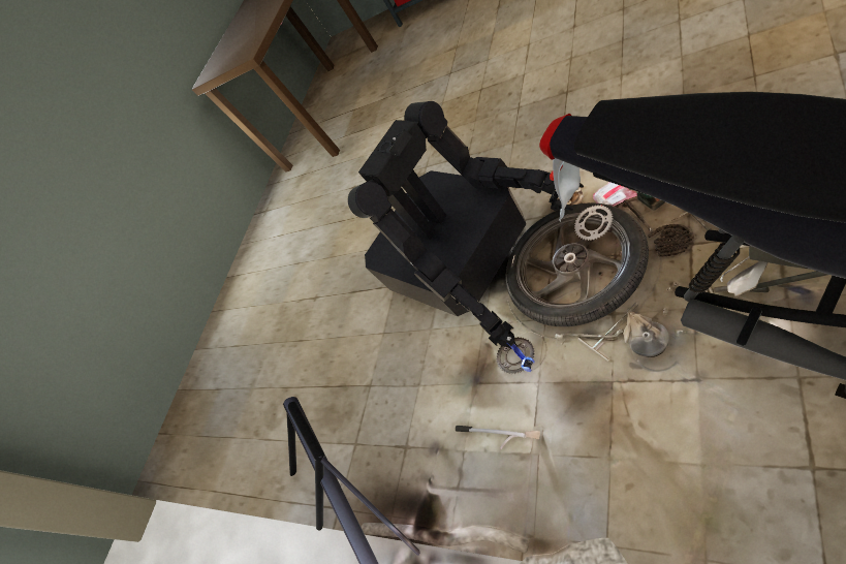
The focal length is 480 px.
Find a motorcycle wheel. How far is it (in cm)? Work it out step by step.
Pixel: (591, 309)
Endpoints: (510, 298), (643, 231)
Span in the image = sqrt((643 - 510)**2 + (298 - 231)**2) = 149 px
True span ~ 59.1 cm
Depth = focal length * true span / span in the image = 480 * 59.1 / 149 = 190.4 cm
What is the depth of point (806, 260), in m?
1.05
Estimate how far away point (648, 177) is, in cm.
114.6
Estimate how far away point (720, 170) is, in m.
0.98
